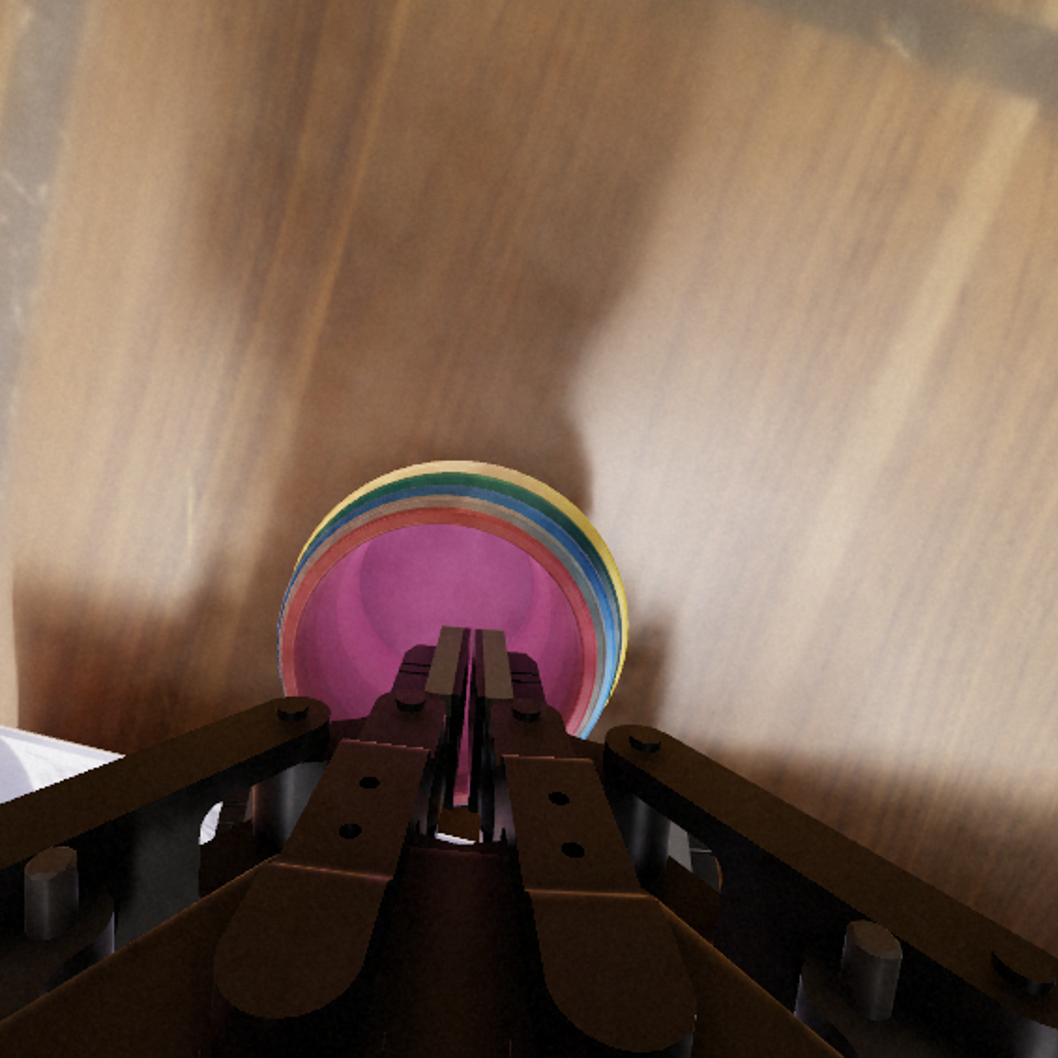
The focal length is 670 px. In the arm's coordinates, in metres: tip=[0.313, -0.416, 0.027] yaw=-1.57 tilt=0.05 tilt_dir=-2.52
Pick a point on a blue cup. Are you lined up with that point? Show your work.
Blue cup: at (527, 512)
Where the gripper would land: (469, 595)
Offset right in the image ≈ 0.010 m
Offset up in the image ≈ 0.038 m
Image right, in the arm's axes = (cos(yaw), sin(yaw)) = (cos(-1.57), sin(-1.57)) = (0.001, -1.000)
Image up, in the arm's axes = (-sin(yaw), cos(yaw)) = (1.000, 0.001)
Move = offset right × image right + offset up × image up = 0.010 × (0.001, -1.000) + 0.038 × (1.000, 0.001) = (0.038, -0.010) m
New position = tip + move = (0.313, -0.416) + (0.038, -0.010) = (0.351, -0.426) m
Distance to move = √(0.038² + (-0.010)²) = 0.039 m
Lined up (within 0.02 m)? 0.039 ≥ 0.02, so no
